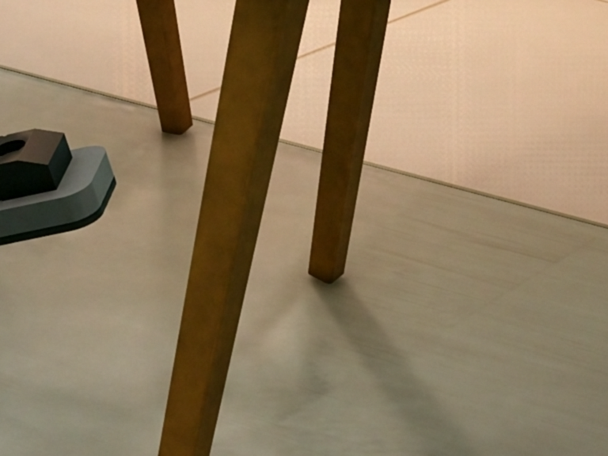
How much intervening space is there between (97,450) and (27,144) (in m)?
0.93

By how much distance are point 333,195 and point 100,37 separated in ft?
1.92

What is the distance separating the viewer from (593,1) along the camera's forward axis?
230.6 cm

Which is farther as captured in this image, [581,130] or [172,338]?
[581,130]

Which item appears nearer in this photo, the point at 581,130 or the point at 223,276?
the point at 223,276

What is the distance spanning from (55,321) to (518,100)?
1.971 feet

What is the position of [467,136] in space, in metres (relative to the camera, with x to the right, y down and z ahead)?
(0.121, -0.068, 1.937)

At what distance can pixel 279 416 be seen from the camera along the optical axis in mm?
1432

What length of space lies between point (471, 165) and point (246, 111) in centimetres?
70.9

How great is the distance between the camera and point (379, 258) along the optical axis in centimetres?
166.3

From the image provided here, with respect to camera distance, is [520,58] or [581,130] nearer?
[581,130]

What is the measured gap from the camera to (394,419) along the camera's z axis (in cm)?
143.7

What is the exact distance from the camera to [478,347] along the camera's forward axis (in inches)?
60.52

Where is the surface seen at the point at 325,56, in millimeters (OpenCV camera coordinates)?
(18, -138, 2105)

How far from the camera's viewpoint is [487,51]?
7.038 ft

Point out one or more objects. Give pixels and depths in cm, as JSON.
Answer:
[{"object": "chair", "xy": [224, 200], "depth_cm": 119.9}]

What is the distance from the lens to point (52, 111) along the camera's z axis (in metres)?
1.90

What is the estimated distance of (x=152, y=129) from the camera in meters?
1.87
